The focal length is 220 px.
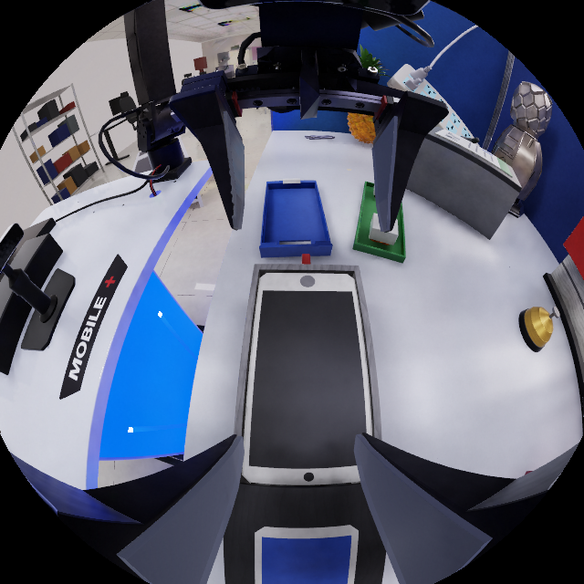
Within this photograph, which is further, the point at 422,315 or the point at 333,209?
the point at 333,209

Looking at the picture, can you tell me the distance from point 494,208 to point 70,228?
0.704 metres

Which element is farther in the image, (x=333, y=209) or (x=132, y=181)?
(x=132, y=181)

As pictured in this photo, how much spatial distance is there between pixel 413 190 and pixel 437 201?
0.039 metres

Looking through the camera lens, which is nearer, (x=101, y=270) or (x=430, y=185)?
(x=101, y=270)

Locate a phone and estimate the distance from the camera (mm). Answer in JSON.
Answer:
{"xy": [307, 313], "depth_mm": 120}

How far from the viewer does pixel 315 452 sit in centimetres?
7.9

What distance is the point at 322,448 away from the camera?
0.080 meters

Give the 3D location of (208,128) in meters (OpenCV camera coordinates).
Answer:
(-0.042, -0.082, 0.086)

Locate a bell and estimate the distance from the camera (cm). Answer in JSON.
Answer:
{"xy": [541, 334], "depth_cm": 12.2}

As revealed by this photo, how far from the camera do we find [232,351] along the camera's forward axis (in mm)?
152

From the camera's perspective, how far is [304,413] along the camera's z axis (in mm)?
90

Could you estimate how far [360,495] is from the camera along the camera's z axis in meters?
0.064

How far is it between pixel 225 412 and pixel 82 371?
15.4cm

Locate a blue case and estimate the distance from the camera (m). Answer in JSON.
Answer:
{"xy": [294, 221], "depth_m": 0.227}

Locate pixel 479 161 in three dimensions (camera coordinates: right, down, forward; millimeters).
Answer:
(230, -161, 172)

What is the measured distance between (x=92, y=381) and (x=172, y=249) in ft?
4.254

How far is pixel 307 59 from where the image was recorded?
70 millimetres

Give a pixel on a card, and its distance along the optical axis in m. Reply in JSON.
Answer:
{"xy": [438, 133], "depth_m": 0.202}

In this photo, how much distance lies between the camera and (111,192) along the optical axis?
1.071 feet

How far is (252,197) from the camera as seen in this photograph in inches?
10.24
